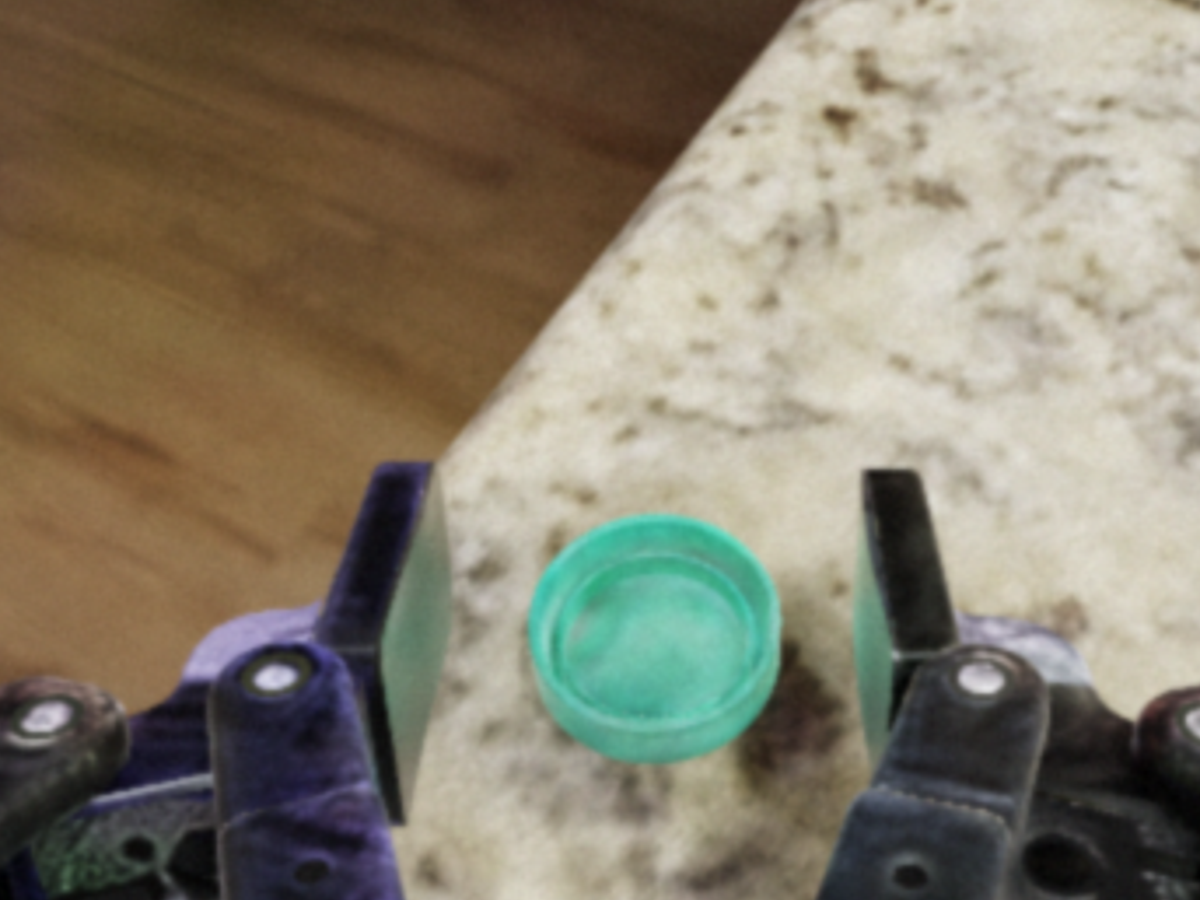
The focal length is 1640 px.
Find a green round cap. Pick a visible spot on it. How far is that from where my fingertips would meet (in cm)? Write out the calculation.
Where the fingertips would meet: at (651, 521), depth ≈ 19.0 cm
Green round cap: at (666, 607), depth ≈ 20.9 cm
Ahead = object depth − fingertip depth = 20.9 − 19.0 = 1.9 cm
Right of the fingertips ≈ 0.1 cm
Down from the fingertips ≈ 1.3 cm
Total distance = √(ahead² + right² + down²) = √(1.9² + 0.1² + 1.3²) = 2.3 cm
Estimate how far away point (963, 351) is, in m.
0.238
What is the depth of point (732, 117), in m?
0.275
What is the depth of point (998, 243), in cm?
25.2
